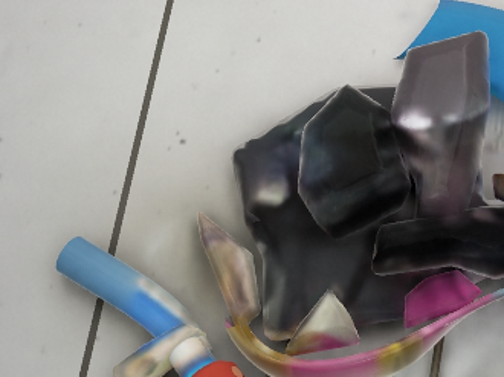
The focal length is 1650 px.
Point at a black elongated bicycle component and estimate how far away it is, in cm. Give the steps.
Location: (414, 249)
Endpoints: (481, 207), (481, 274)
Size in the image = 274 - 207 = 67 px
True size ≈ 3.8 cm
Distance = focal length * true size / size in the image = 1650 * 3.8 / 67 = 93.6 cm
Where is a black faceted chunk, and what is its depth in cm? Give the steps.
Location: (341, 194)
Endpoints: (321, 108), (378, 221)
Size in the image = sqrt((378 - 321)^2 + (221 - 108)^2) = 127 px
True size ≈ 7.4 cm
Distance = focal length * true size / size in the image = 1650 * 7.4 / 127 = 96.1 cm
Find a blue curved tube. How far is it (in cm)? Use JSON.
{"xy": [121, 292], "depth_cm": 95.6}
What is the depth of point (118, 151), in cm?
102.4
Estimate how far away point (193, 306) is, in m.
0.975
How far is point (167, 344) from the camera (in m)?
0.934
